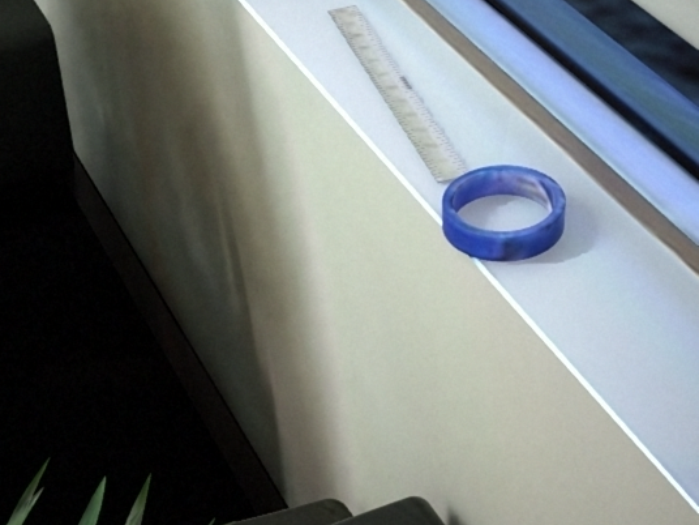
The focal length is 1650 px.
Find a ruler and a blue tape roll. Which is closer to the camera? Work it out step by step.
Ruler: at (360, 38), depth ≈ 156.8 cm
Blue tape roll: at (543, 190), depth ≈ 132.1 cm
Depths: 132.1 < 156.8
Closer to the camera: blue tape roll
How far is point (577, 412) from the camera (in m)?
1.18
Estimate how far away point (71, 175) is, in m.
2.85
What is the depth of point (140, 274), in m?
2.52
